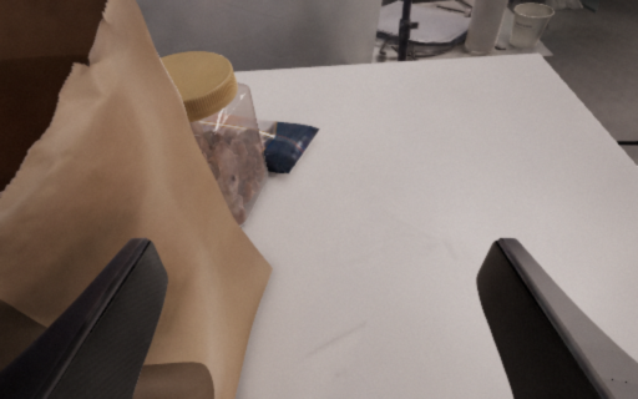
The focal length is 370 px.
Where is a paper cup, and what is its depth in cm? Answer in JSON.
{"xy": [532, 18], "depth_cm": 86.7}
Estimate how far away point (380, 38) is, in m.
1.002
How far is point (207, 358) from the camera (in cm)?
20.6
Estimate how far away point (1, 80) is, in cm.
24.3
